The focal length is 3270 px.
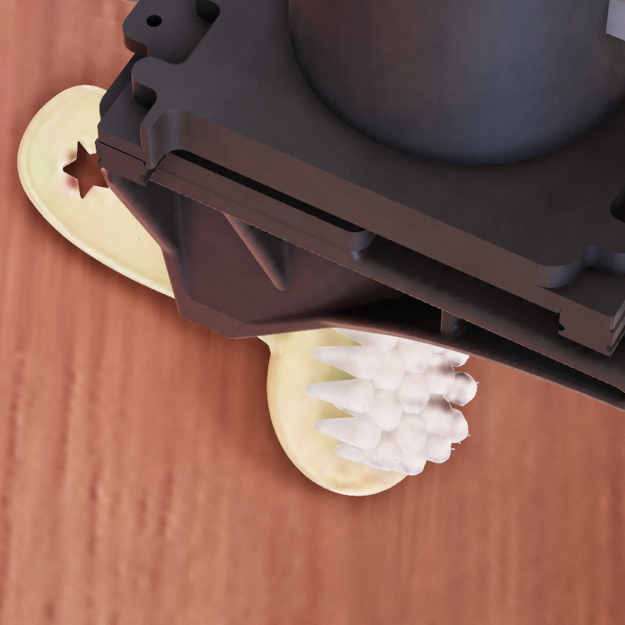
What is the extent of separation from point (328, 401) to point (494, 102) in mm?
122

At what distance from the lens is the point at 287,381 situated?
59.7 centimetres

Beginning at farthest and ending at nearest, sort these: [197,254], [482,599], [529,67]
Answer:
[482,599], [197,254], [529,67]

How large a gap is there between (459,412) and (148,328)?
0.197 ft

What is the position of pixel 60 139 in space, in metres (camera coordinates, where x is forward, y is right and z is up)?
(0.603, -0.047, 0.032)

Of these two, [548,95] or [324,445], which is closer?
[548,95]

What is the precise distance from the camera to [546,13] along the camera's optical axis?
47.1cm

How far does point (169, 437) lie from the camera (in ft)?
1.990

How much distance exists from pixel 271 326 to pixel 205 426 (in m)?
0.033

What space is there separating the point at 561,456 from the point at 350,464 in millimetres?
54

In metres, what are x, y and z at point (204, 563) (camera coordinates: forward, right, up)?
(0.603, -0.020, -0.046)

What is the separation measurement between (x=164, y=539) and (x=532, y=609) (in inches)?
3.05

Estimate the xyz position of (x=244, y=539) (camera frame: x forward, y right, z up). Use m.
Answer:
(0.607, -0.013, -0.042)

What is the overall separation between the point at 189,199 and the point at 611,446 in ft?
0.407

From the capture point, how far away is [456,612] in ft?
2.043

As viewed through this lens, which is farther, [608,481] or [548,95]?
[608,481]

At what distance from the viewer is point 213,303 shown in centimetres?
59.2

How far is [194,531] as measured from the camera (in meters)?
0.604

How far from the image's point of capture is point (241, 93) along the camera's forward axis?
1.660 ft

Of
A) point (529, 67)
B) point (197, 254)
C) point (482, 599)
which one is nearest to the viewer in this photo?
point (529, 67)

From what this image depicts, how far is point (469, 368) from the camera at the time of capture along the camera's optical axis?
63.8 cm

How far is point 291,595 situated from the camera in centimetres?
60.9

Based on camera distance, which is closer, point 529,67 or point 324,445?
point 529,67
